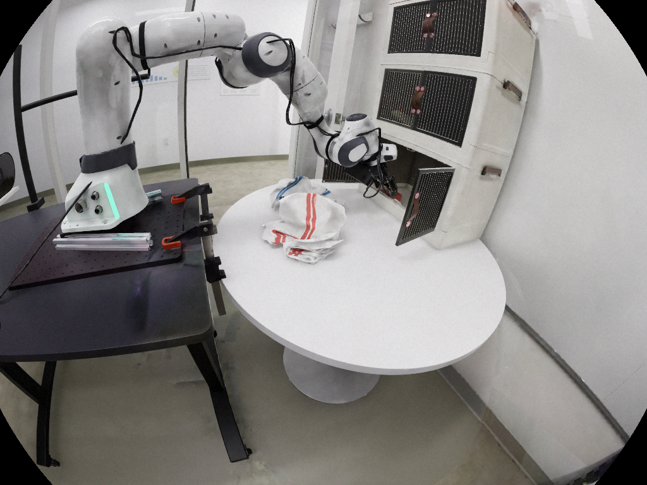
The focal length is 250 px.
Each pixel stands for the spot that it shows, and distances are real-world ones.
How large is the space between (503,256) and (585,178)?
1.397ft

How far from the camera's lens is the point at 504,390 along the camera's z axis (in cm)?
76.2

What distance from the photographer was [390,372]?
0.383m

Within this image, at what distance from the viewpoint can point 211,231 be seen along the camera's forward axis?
0.436m

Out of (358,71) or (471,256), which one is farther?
(358,71)

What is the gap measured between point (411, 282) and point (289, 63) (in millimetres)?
571

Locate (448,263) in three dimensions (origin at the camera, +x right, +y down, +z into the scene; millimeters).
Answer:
(364, 60, 663)

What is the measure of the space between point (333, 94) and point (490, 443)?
192.2 cm

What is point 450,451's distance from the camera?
740mm

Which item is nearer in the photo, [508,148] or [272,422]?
[508,148]

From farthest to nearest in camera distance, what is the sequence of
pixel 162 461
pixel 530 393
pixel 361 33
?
pixel 361 33, pixel 530 393, pixel 162 461

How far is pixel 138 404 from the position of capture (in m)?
0.735

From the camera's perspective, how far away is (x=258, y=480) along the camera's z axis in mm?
616

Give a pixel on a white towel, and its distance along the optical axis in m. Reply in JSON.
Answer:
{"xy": [310, 227], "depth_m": 0.599}

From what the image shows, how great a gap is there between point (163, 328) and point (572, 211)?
1.045 metres

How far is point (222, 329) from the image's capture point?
1202 mm

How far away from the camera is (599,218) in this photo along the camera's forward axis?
0.418 metres

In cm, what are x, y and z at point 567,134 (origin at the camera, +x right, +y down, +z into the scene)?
(76.0, -33.7, 46.0)
